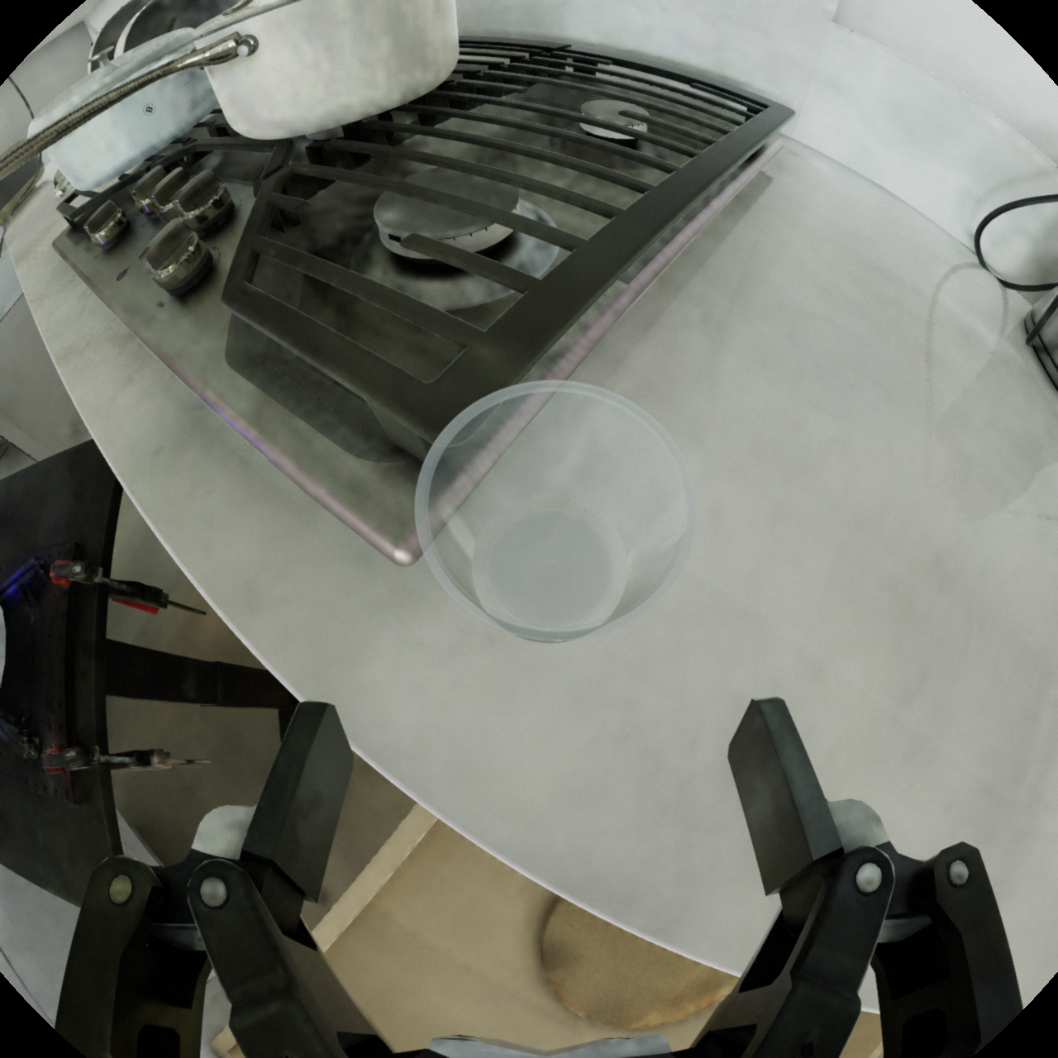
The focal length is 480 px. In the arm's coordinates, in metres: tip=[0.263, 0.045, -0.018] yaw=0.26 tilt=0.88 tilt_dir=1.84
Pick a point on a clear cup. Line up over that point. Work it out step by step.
Clear cup: pixel (561, 476)
Going straight down, the gripper lands at: (540, 693)
Offset right in the image ~ 0.008 m
Offset up in the image ~ 0.076 m
Image right, in the arm's axes = (cos(yaw), sin(yaw)) = (cos(0.26), sin(0.26)) = (0.966, 0.257)
Image up, in the arm's axes = (-sin(yaw), cos(yaw)) = (-0.257, 0.966)
Move = offset right * image right + offset up * image up = 0.008 * (0.966, 0.257) + 0.076 * (-0.257, 0.966) = (-0.012, 0.075) m
Target = tip + move = (0.263, 0.045) + (-0.012, 0.075) = (0.251, 0.120) m
Distance to move = sqrt((-0.012)**2 + 0.075**2) = 0.076 m
Lined up before moving (within 0.02 m)? 0.076 >= 0.02, so no
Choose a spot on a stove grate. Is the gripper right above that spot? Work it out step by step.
Stove grate: pixel (542, 326)
Going straight down, the gripper lands at: (540, 693)
Offset right in the image ~ 0.002 m
Offset up in the image ~ 0.120 m
Image right, in the arm's axes = (cos(yaw), sin(yaw)) = (cos(0.26), sin(0.26)) = (0.966, 0.257)
Image up, in the arm's axes = (-sin(yaw), cos(yaw)) = (-0.257, 0.966)
Move = offset right * image right + offset up * image up = 0.002 * (0.966, 0.257) + 0.120 * (-0.257, 0.966) = (-0.029, 0.116) m
Target = tip + move = (0.263, 0.045) + (-0.029, 0.116) = (0.234, 0.161) m
Distance to move = sqrt((-0.029)**2 + 0.116**2) = 0.120 m
Lined up (within 0.02 m)? 0.120 >= 0.02, so no
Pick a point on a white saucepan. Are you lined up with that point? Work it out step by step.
White saucepan: pixel (381, 63)
Going straight down, the gripper lands at: (540, 693)
Offset right in the image ~ -0.098 m
Offset up in the image ~ 0.347 m
Image right, in the arm's axes = (cos(yaw), sin(yaw)) = (cos(0.26), sin(0.26)) = (0.966, 0.257)
Image up, in the arm's axes = (-sin(yaw), cos(yaw)) = (-0.257, 0.966)
Move = offset right * image right + offset up * image up = -0.098 * (0.966, 0.257) + 0.347 * (-0.257, 0.966) = (-0.184, 0.310) m
Target = tip + move = (0.263, 0.045) + (-0.184, 0.310) = (0.079, 0.355) m
Distance to move = sqrt((-0.184)**2 + 0.310**2) = 0.360 m
Lined up (within 0.02 m)? 0.360 >= 0.02, so no
